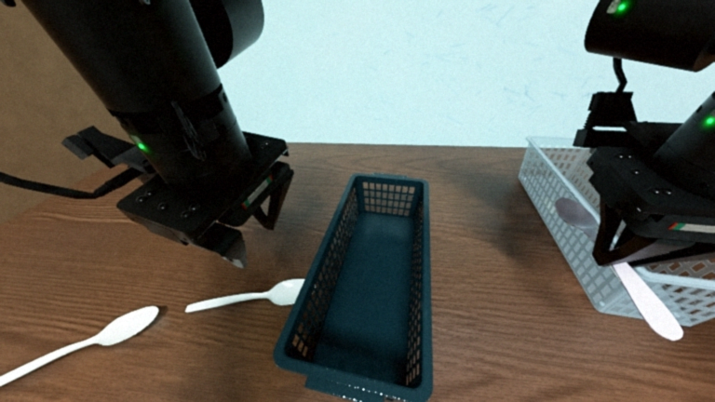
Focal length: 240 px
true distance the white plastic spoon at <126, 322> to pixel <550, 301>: 53 cm
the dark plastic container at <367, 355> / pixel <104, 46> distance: 31 cm
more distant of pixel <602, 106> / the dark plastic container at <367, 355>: the dark plastic container at <367, 355>
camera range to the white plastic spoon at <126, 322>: 30 cm
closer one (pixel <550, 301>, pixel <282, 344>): pixel <282, 344>
